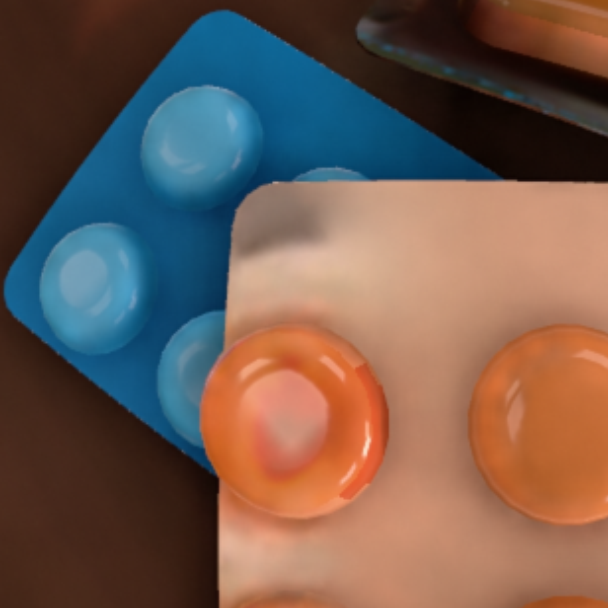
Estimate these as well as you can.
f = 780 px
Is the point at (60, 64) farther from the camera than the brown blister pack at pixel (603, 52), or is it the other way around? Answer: The point at (60, 64)
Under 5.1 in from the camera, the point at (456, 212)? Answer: Yes
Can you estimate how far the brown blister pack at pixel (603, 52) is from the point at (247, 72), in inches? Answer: 1.5 in
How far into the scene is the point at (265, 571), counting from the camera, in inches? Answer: 2.7 in
